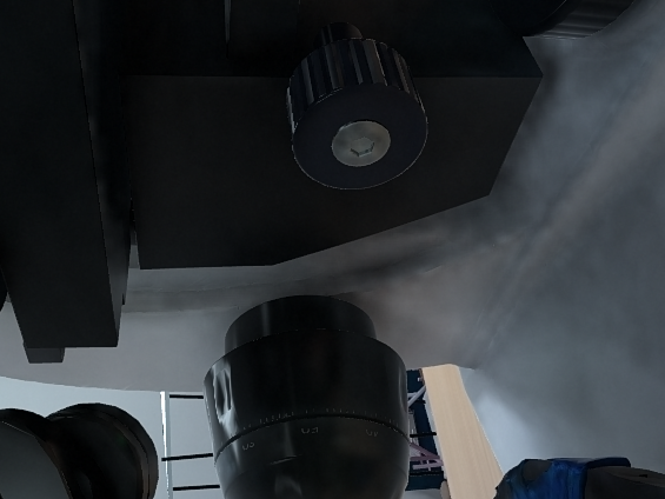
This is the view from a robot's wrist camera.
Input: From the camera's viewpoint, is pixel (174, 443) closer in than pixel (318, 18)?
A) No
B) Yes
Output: A) No
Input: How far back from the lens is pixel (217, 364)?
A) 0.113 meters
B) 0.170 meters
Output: B) 0.170 meters
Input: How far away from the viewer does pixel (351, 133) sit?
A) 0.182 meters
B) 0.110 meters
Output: B) 0.110 meters
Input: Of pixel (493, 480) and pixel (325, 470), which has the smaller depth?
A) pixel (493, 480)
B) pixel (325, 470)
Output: B) pixel (325, 470)
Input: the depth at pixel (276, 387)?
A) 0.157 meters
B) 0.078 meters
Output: A) 0.157 meters
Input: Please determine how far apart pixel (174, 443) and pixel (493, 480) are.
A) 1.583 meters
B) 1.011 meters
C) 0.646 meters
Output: A) 1.583 meters
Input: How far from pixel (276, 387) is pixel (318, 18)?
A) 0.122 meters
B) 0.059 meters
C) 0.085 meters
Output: C) 0.085 meters
